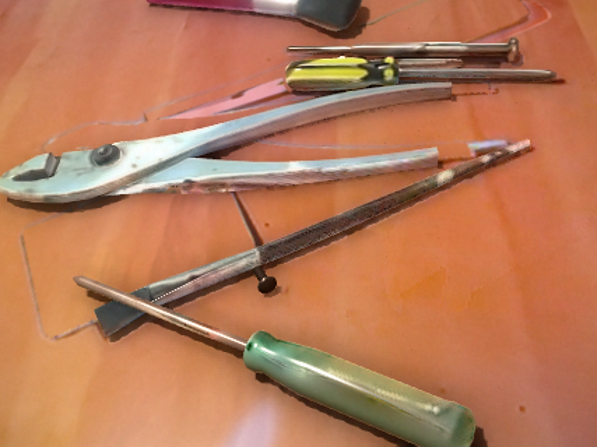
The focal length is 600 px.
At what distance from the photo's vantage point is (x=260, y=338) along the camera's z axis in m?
0.191

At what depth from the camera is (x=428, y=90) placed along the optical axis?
27.2 cm

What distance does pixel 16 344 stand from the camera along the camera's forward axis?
21.5 cm

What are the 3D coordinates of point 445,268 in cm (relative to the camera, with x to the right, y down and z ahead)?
(5.3, 1.6, 21.8)

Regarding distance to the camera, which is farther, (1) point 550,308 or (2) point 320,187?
(2) point 320,187

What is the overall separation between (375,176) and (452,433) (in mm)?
115

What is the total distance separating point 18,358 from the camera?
0.212 m

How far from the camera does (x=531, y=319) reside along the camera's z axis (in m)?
0.201

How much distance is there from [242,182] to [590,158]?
5.61 inches

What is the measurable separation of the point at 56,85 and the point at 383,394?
240mm

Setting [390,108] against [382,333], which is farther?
[390,108]

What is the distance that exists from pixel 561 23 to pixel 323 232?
0.595ft

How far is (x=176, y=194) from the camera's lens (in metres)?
0.255

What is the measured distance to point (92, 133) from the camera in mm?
287

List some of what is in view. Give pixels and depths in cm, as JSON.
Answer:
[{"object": "silver pliers", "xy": [155, 169], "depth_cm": 25.6}, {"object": "dark screw", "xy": [270, 281], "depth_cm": 21.4}, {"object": "green screwdriver", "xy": [334, 382], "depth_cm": 17.9}]

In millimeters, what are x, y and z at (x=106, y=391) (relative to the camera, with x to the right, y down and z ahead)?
(-64, 56, 200)

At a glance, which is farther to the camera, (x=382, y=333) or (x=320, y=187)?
(x=320, y=187)

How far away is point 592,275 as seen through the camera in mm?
210
